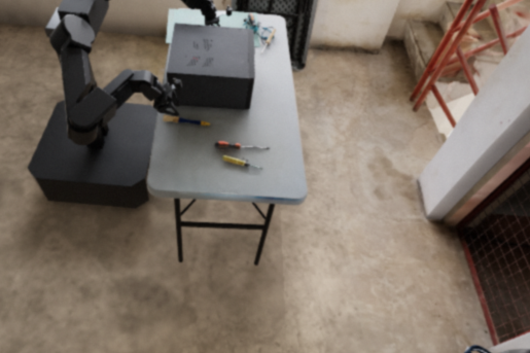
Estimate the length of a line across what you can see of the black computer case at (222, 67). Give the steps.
Real size ≈ 35.8 cm
Edges: (167, 63), (255, 70)
Size in the image = √((255 - 167)² + (70 - 63)²) = 88 px
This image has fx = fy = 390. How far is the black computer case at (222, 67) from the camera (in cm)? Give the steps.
Distance = focal length · real size / size in the image = 390 · 35.8 / 88 = 158.7 cm
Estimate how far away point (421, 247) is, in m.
2.23
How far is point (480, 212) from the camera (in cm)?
210.9
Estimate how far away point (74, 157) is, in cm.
208.8
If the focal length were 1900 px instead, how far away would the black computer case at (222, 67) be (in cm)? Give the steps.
Distance = focal length · real size / size in the image = 1900 · 35.8 / 88 = 773.0 cm
